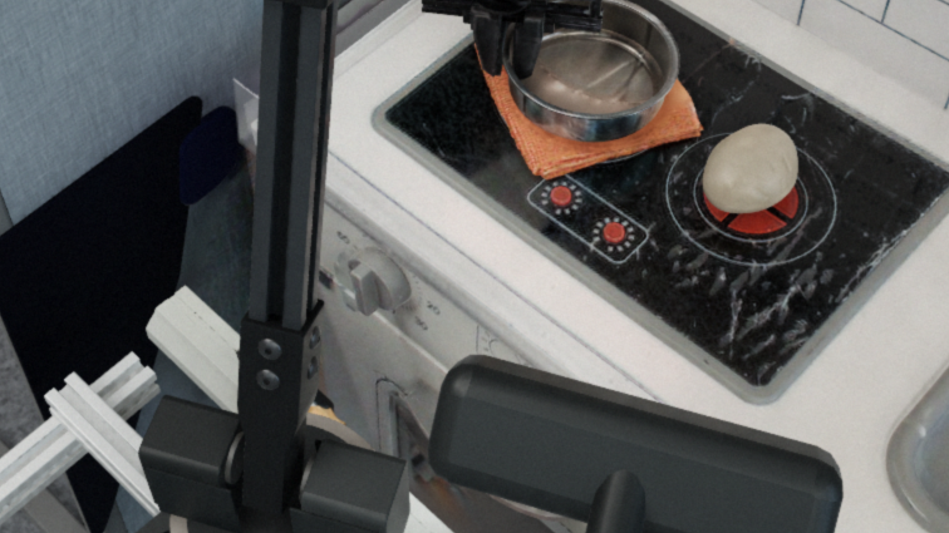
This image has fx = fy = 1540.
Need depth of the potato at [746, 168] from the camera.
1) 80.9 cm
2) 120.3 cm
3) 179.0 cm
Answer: 1) 80.9 cm
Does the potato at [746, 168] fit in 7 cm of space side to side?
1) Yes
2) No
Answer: 1) Yes
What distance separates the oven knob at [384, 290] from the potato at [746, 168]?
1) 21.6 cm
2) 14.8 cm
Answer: 1) 21.6 cm
